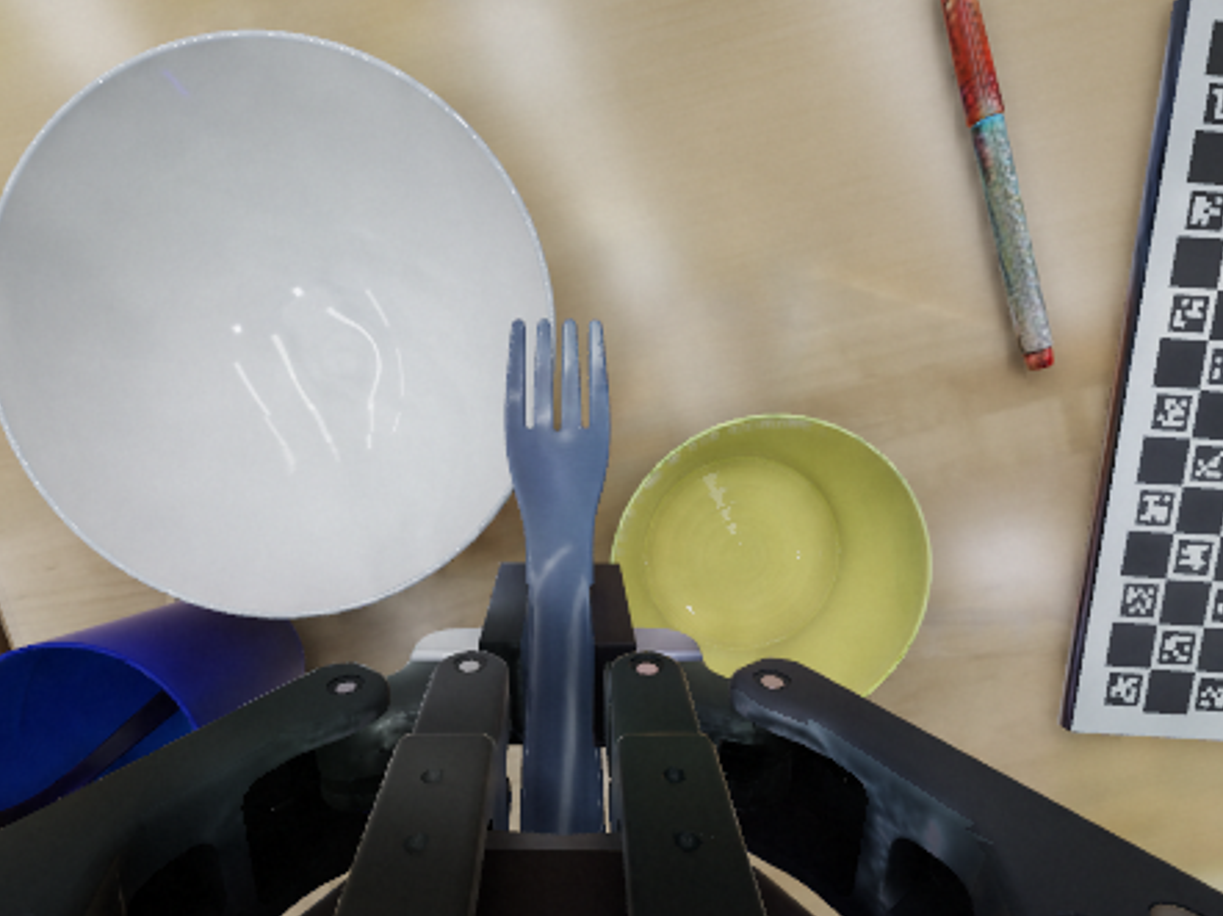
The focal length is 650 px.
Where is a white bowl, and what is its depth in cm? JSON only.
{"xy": [267, 435], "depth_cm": 25.9}
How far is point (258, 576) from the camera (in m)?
0.22
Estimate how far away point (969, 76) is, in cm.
25.2
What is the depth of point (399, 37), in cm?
25.9
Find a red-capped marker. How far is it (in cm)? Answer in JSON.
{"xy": [1027, 297], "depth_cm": 26.1}
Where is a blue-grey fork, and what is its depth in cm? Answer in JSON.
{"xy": [563, 751], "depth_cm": 12.2}
